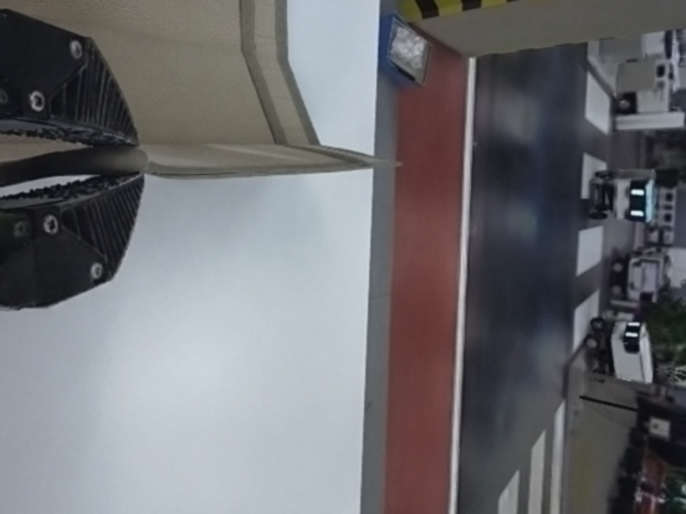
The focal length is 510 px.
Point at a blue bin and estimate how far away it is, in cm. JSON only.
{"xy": [387, 51], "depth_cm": 205.4}
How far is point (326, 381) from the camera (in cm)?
54.8
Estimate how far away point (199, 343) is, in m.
0.405
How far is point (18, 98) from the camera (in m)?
0.118
